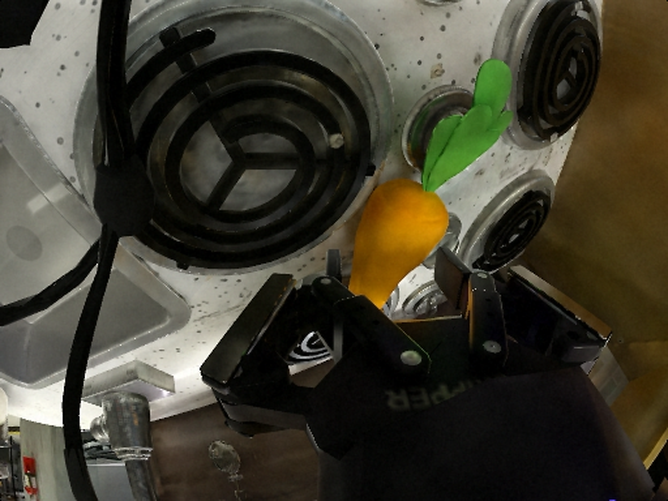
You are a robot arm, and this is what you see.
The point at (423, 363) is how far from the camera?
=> 6.9 centimetres
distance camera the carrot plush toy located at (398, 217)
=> 13.1 centimetres
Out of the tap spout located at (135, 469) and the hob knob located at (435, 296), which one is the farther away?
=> the hob knob
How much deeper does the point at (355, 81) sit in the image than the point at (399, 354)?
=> 2.4 centimetres
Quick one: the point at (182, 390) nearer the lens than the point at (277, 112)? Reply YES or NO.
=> NO
